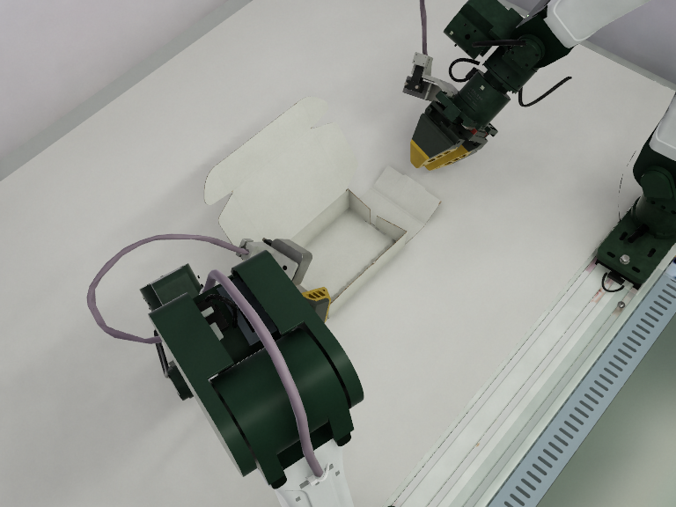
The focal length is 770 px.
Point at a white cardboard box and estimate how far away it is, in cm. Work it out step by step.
Pixel: (298, 157)
Edge pixels: (244, 143), (385, 264)
Size in pixels = √((385 - 244)² + (264 - 143)²) = 186 px
Real size ≈ 23.3 cm
Distance = focal length × real size / size in pixels = 770 × 23.3 / 186 = 96.5 cm
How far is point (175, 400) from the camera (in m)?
0.91
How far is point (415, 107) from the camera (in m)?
1.16
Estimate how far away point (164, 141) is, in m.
1.13
